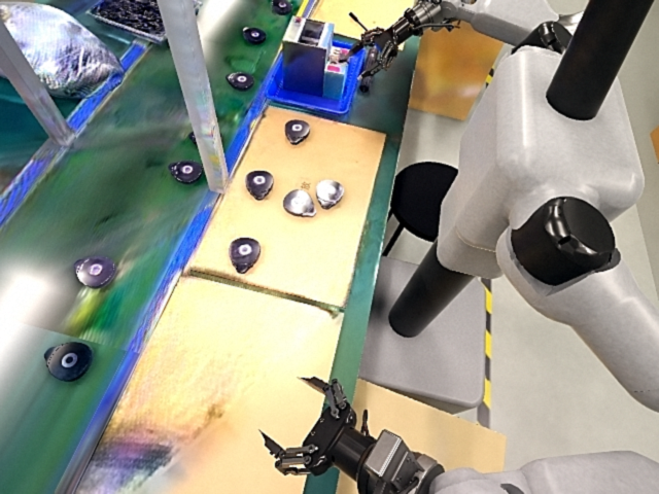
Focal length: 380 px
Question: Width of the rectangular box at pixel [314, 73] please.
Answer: roughly 193 mm

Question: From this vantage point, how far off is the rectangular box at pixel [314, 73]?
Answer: roughly 1092 mm

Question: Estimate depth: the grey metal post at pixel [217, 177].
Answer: roughly 885 mm

